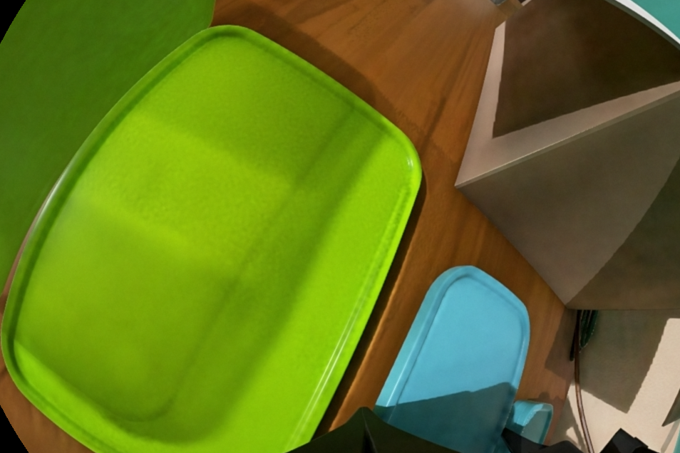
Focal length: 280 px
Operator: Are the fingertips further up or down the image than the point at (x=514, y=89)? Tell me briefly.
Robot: The fingertips are further down in the image.
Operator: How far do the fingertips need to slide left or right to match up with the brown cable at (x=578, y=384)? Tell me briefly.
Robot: Around 24.7 cm right.
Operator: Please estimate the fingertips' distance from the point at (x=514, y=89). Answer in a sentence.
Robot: I estimate 24.7 cm.
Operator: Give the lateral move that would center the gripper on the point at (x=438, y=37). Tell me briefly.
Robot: Roughly 8.0 cm right for the point at (x=438, y=37).
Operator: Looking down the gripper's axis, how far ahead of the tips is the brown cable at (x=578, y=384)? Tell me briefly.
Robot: About 10.4 cm along the axis.
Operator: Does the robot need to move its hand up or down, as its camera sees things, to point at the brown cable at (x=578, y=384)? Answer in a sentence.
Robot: Move the hand down.
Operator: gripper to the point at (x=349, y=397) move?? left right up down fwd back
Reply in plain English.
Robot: 0.7 cm left, 0.1 cm up and 1.7 cm forward, relative to the hand.
